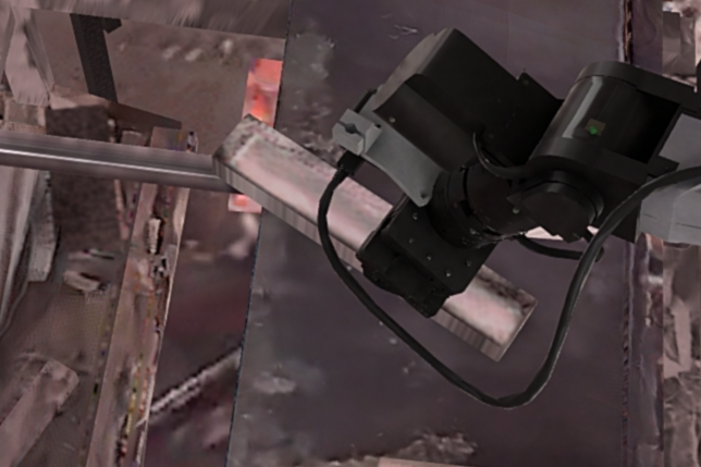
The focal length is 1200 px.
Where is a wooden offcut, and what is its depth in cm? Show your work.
Location: (278, 168)
Endpoints: (262, 206), (301, 146)
Span in pixels = √((301 − 262)² + (206 − 146)²) = 72 px
True span ≈ 5.4 cm
Depth = focal length × true span ÷ span in pixels = 1200 × 5.4 ÷ 72 = 90.0 cm
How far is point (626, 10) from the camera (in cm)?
102.4
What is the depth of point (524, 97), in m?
0.67
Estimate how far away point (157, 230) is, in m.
1.22
